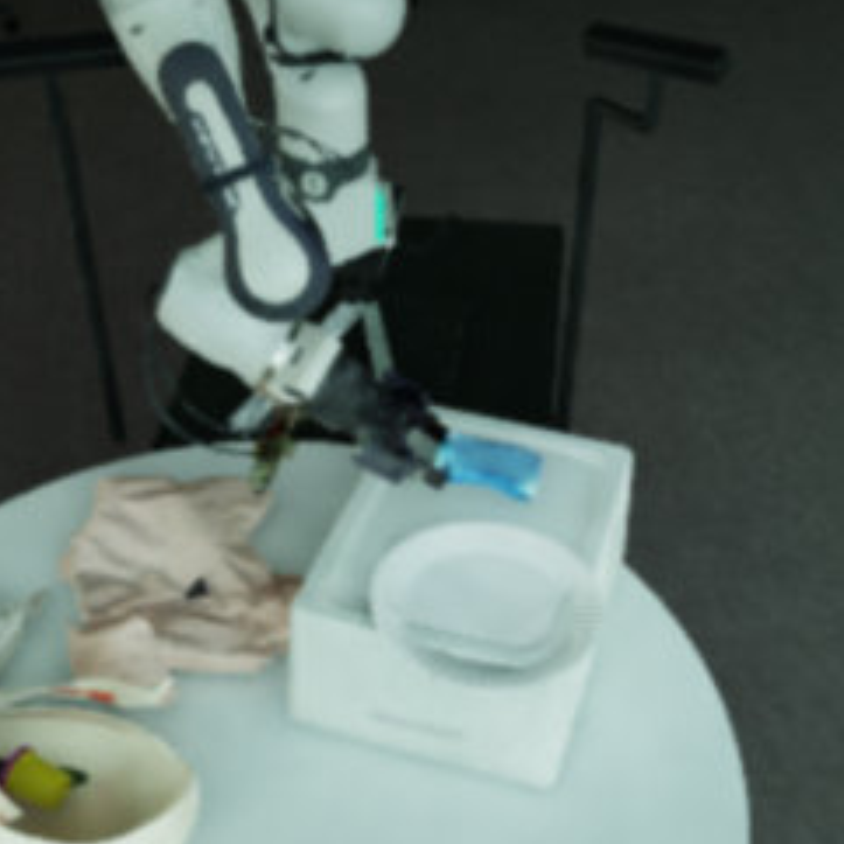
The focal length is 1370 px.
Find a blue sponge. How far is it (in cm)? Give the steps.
Location: (523, 481)
Opposite edges: (437, 451), (539, 478)
Apparent size = √((539 - 437)² + (478 - 451)²) = 106 px
Physical size ≈ 11.1 cm
Depth = focal length · physical size / apparent size = 1370 · 11.1 / 106 = 143.5 cm
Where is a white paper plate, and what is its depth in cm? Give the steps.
Location: (516, 565)
Opposite edges: (371, 607), (605, 607)
Apparent size = 605 - 371 = 234 px
Physical size ≈ 22.6 cm
Depth = focal length · physical size / apparent size = 1370 · 22.6 / 234 = 132.3 cm
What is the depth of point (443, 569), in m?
1.37
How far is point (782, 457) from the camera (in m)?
2.92
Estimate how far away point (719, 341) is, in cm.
322.8
